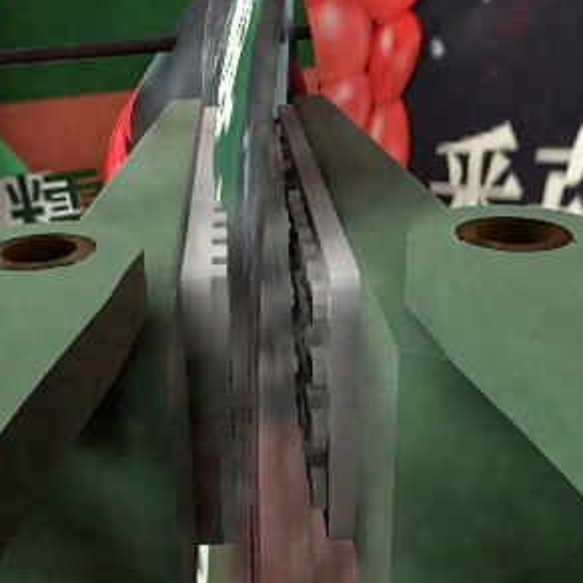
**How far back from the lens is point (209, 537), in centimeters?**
6.4 cm

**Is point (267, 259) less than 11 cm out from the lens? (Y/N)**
Y

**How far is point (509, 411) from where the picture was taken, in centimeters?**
3.7 cm

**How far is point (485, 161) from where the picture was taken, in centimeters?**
15.3 cm

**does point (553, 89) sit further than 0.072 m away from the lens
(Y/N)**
Y

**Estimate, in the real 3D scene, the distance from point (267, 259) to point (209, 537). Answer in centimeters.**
2.4 cm

